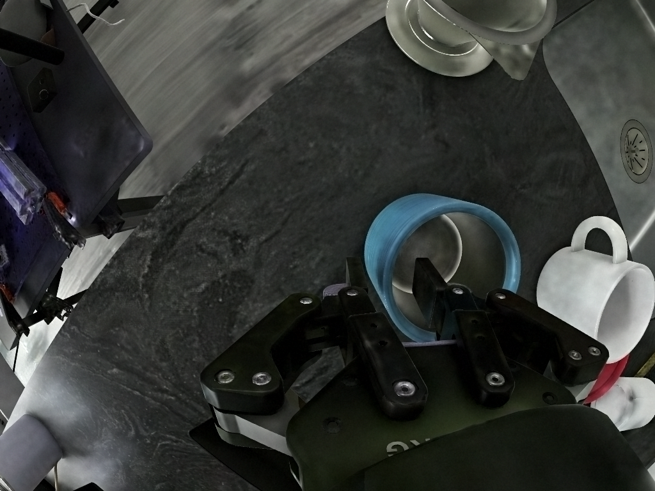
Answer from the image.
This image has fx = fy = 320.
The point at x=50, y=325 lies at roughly 121.6 cm from the camera.
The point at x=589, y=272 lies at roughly 18.4 cm from the camera.
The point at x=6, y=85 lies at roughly 31.0 cm from the camera.
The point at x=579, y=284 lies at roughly 18.8 cm from the camera.
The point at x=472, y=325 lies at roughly 9.4 cm from the camera.
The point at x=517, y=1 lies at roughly 14.5 cm from the camera.
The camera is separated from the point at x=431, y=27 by 18.3 cm.
